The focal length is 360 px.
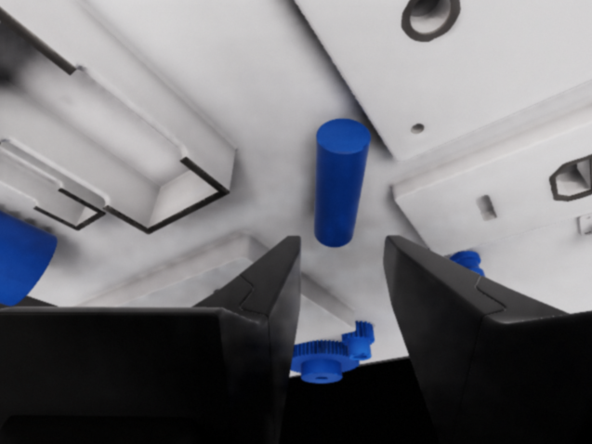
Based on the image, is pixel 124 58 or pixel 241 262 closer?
pixel 124 58

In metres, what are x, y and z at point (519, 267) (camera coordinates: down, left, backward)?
(0.024, -0.116, -0.185)

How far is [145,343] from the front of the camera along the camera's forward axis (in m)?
0.037

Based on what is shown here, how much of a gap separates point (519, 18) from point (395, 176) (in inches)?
2.37

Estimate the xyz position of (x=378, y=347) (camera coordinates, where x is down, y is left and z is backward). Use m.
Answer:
(0.101, -0.067, -0.287)

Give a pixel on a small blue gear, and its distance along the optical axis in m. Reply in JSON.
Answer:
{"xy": [361, 351], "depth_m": 0.233}

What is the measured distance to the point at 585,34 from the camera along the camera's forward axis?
8.3 centimetres

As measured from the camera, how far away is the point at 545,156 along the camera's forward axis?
11.3 centimetres

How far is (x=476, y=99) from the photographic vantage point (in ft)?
0.316

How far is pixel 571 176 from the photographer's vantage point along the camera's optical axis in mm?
132

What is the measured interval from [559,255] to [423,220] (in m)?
0.089

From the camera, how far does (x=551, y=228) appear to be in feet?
0.516

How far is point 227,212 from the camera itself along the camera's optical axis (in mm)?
148

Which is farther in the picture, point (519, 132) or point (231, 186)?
point (231, 186)

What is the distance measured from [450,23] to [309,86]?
0.038 meters

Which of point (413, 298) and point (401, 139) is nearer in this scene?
point (413, 298)

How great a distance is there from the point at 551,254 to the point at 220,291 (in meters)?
0.175

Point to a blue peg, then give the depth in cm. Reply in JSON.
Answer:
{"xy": [353, 142], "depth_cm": 10.4}

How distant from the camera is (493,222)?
14.0 cm
